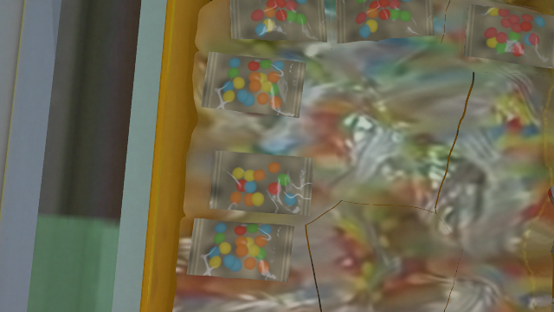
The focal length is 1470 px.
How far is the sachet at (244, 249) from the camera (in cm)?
46.6
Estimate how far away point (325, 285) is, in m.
0.461
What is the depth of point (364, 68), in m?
0.486
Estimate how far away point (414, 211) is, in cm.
47.3
